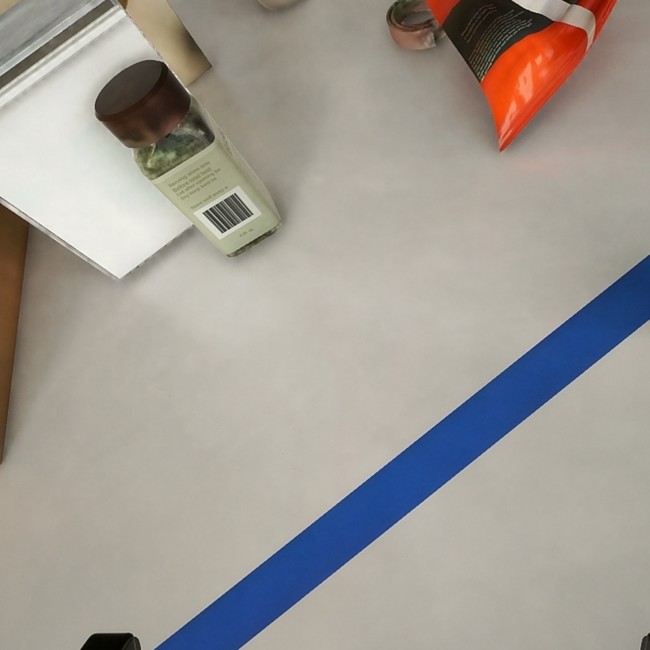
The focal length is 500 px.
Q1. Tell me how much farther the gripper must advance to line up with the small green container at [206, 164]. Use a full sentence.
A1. The along-axis distance from the fingertips to the small green container at [206, 164] works out to 205 mm.

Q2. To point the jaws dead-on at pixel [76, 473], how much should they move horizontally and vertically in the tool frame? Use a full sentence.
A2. Aligning the claw with pixel [76, 473] in gripper coordinates takes 182 mm to the left and 77 mm down.

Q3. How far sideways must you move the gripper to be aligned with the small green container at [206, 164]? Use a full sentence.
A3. With respect to the gripper tips, the lateral displacement of the small green container at [206, 164] is 102 mm to the left.

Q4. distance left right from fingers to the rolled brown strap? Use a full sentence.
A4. The lateral offset of the rolled brown strap from the gripper fingertips is 23 mm to the right.

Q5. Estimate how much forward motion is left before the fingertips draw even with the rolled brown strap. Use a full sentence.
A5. In the pointing direction, the distance still to close between the jaws and the rolled brown strap is 316 mm.

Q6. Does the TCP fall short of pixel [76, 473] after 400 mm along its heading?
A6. no

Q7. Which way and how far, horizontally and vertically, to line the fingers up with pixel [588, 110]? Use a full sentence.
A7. Pointing the fingers straight at pixel [588, 110] calls for a shift of 111 mm to the right and 123 mm up.

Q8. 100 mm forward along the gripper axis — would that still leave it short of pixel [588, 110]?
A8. yes

